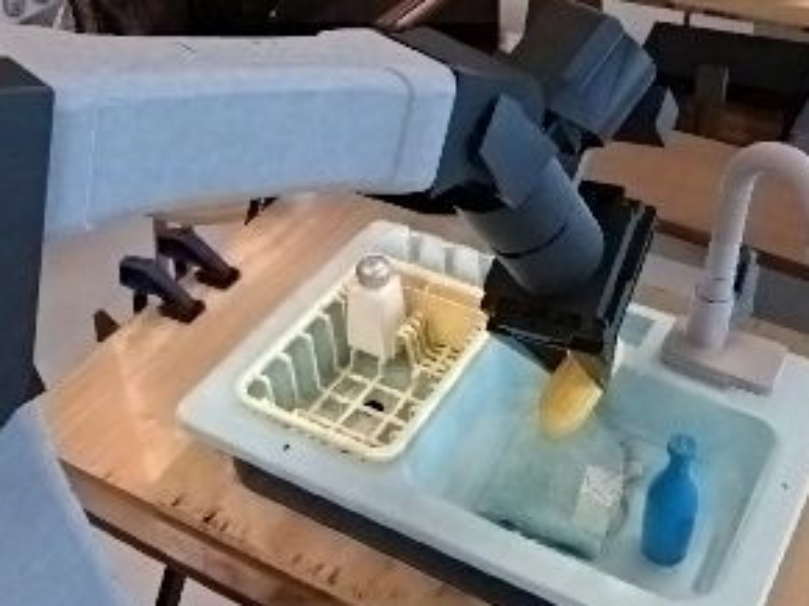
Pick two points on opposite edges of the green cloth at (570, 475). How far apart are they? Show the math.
True size: about 8.7 cm
Endpoints: (508, 444), (619, 500)
Size in pixels = sqrt((619 - 508)^2 + (500 - 444)^2) = 124 px
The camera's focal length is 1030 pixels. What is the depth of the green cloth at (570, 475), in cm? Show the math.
Distance from the camera = focal length * true size / size in pixels = 1030 * 8.7 / 124 = 72.3 cm
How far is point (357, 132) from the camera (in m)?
0.405
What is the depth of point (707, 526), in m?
0.690
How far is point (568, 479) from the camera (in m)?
0.710
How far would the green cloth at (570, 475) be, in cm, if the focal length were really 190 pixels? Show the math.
Distance from the camera = focal length * true size / size in pixels = 190 * 8.7 / 124 = 13.3 cm
